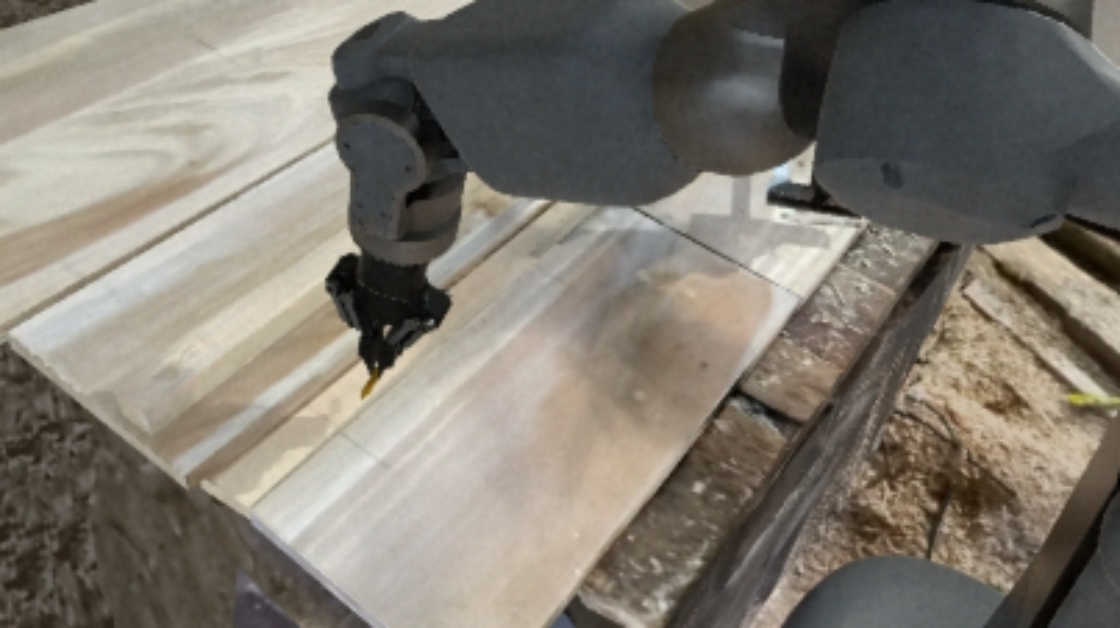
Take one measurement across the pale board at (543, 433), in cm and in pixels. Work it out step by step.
Physical span: about 24.3 cm
Edge pixels: (436, 349), (641, 509)
Apparent span = sqrt((641 - 436)^2 + (509 - 349)^2) = 260 px
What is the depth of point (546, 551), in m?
0.775
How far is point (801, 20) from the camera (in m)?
0.366
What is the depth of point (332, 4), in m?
1.281
